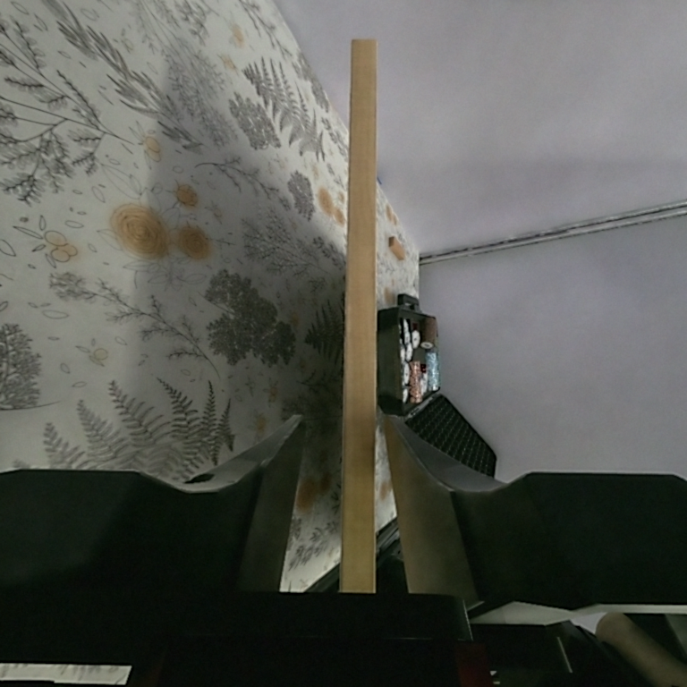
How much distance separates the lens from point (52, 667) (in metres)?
0.163

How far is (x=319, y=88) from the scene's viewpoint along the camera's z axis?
44.5 cm

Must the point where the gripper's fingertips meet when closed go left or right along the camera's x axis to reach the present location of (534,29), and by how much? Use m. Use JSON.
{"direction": "right", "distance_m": 0.247}

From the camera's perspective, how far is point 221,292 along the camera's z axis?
272 millimetres

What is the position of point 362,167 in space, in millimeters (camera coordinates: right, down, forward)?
(11, -97, 161)

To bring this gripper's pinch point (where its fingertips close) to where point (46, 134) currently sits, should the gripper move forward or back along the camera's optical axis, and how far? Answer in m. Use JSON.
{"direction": "forward", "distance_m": 0.028}

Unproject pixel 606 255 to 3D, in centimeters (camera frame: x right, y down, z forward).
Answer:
(65.9, -22.0, 72.8)

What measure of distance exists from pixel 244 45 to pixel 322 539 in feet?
1.951

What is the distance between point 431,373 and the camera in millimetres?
737

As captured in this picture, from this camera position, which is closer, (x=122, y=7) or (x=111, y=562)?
(x=111, y=562)

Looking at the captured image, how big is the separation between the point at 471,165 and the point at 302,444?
67.1 cm

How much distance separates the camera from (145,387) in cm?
21.1

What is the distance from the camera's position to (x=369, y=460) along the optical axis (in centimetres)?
13.8

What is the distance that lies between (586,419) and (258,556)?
0.867m

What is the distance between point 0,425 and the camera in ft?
0.495

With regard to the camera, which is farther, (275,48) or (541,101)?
(541,101)

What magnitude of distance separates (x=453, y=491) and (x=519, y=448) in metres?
0.843

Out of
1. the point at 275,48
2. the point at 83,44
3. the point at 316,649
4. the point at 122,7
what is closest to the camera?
the point at 316,649

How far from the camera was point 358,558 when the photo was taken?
132mm

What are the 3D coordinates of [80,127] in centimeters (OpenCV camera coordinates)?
(-16.8, -13.8, 18.7)

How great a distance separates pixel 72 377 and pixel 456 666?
23.1 centimetres

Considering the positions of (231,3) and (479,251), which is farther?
(479,251)

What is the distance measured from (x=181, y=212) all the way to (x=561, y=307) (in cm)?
87.2

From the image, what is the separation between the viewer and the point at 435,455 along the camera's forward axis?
0.304 ft

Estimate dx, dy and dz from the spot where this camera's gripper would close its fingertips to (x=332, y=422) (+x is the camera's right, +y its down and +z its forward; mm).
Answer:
(-17, 82, 281)

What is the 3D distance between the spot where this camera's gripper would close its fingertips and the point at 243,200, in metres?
0.262

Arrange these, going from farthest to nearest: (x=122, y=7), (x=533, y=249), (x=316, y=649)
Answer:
(x=533, y=249) → (x=122, y=7) → (x=316, y=649)
